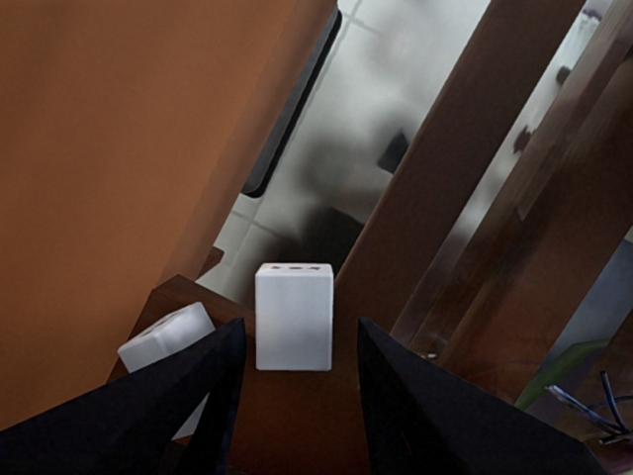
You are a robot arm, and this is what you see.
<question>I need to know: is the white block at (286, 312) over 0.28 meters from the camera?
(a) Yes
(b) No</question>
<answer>(b) No</answer>
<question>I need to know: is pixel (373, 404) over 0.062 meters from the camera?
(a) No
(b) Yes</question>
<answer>(b) Yes</answer>
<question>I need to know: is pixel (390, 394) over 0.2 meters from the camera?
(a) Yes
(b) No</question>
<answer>(b) No</answer>
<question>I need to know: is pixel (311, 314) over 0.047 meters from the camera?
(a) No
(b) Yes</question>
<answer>(b) Yes</answer>
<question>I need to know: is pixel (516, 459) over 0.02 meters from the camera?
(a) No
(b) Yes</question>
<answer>(b) Yes</answer>
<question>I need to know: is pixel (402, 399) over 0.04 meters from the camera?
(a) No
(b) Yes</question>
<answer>(b) Yes</answer>
